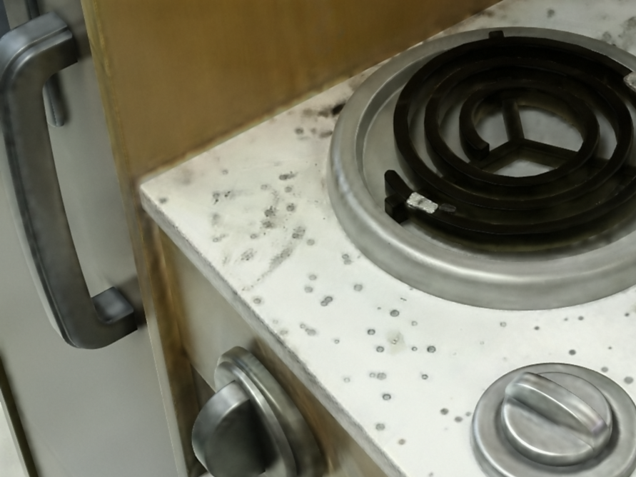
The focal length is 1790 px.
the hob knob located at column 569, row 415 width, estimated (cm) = 3.4
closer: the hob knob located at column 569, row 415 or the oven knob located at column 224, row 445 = hob knob
